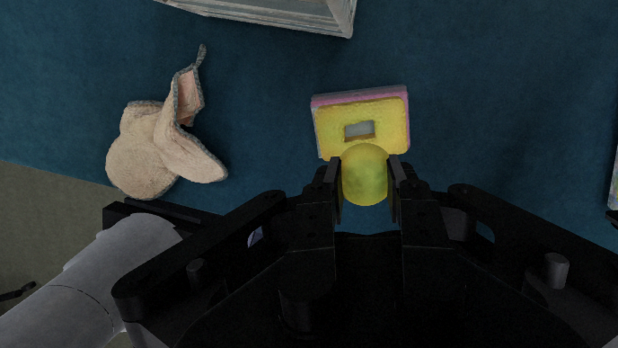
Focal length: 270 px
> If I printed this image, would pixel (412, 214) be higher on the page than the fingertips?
No.
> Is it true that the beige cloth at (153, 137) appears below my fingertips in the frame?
No.
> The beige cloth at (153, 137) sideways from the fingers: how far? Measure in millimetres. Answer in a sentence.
Laterally, the beige cloth at (153, 137) lies away from the gripper tips by 302 mm left.
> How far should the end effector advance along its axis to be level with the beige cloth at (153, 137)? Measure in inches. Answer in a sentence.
Looking down the gripper's axis, the fingertips are behind the beige cloth at (153, 137) by 8.8 in.
